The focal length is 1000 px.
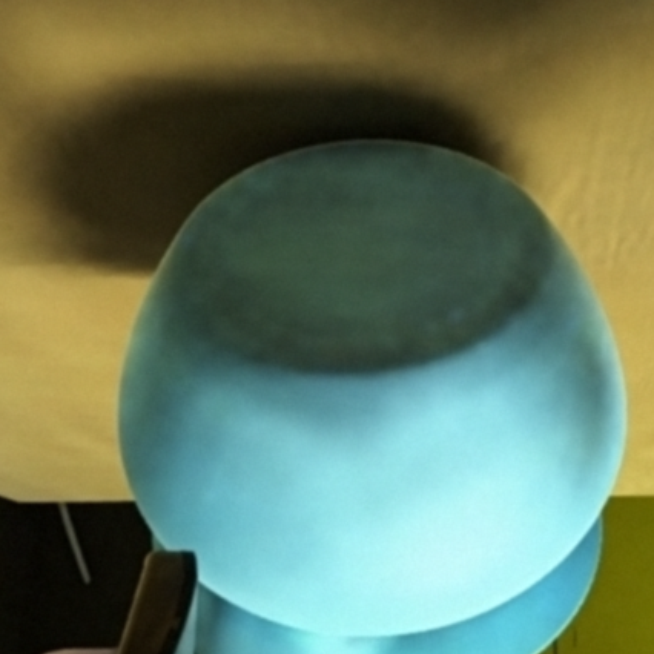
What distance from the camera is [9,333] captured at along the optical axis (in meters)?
0.320

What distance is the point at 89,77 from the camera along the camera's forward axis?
7.10 inches

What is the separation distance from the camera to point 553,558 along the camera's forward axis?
174mm

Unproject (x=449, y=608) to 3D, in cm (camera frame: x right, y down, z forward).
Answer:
(2.1, 4.8, 16.8)

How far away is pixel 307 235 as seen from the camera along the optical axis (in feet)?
0.585

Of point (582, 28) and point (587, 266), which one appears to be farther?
point (587, 266)

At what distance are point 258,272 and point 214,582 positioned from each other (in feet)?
0.181

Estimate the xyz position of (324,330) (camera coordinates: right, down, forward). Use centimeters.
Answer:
(0.0, 0.1, 16.0)

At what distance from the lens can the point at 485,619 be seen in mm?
193

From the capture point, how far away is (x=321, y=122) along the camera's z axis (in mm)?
195

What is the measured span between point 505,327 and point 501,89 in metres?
0.050

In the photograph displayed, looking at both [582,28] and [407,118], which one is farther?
[407,118]

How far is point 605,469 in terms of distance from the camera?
0.177 meters

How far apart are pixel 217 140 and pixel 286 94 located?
0.072ft

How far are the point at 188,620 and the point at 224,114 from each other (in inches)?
3.96

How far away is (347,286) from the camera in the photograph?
16.8 centimetres

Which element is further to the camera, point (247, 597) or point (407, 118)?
point (407, 118)
